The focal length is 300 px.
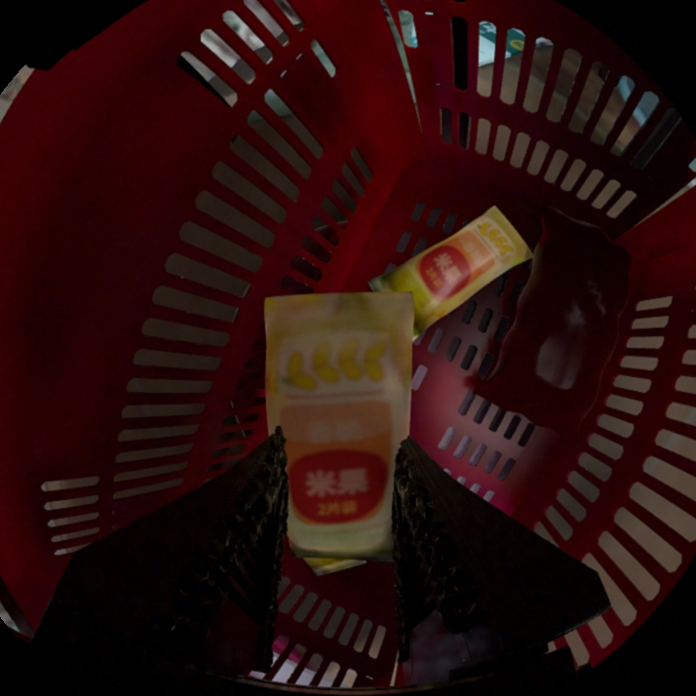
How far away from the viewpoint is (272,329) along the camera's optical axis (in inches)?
3.55

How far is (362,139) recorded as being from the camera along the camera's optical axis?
139 mm

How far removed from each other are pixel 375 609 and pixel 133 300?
0.25 meters

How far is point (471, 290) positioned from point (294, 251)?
98mm

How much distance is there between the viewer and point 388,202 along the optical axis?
0.620ft

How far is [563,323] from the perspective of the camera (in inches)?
4.58

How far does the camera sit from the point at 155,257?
0.08m

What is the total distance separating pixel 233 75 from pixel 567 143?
0.16m

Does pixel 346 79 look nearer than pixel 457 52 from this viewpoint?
Yes

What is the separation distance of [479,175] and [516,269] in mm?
71

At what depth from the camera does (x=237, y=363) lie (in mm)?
142

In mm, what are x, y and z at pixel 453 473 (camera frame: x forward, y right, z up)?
(168, 67, -79)

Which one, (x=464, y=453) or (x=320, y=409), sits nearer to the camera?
(x=320, y=409)

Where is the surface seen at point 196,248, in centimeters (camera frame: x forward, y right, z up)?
(9.6, -5.6, 3.7)

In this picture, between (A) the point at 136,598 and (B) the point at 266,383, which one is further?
(B) the point at 266,383

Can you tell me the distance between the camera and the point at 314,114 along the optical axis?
10.5 cm

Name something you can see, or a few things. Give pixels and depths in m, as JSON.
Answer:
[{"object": "dark red packet", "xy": [547, 362], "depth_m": 0.118}, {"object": "yellow snack packet", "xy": [322, 386], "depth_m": 0.078}, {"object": "red basket", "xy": [45, 211], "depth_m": 0.044}]

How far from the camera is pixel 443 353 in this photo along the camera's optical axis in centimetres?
17.5
